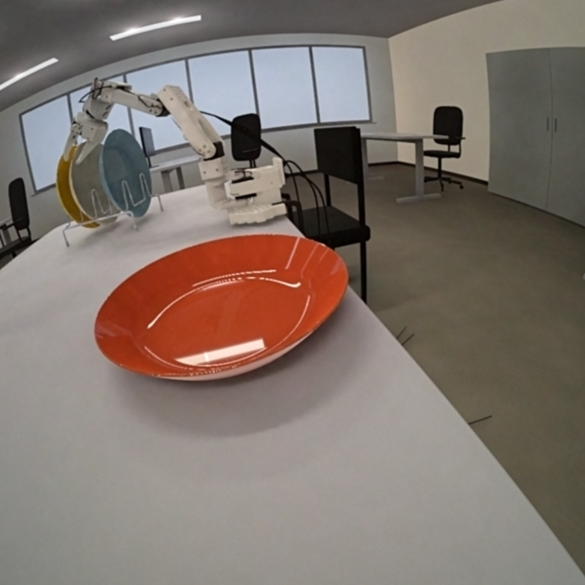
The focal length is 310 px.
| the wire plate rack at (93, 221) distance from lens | 52 cm |
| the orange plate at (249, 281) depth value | 29 cm |
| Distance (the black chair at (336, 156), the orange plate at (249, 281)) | 109 cm |
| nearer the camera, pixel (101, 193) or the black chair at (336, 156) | pixel (101, 193) |
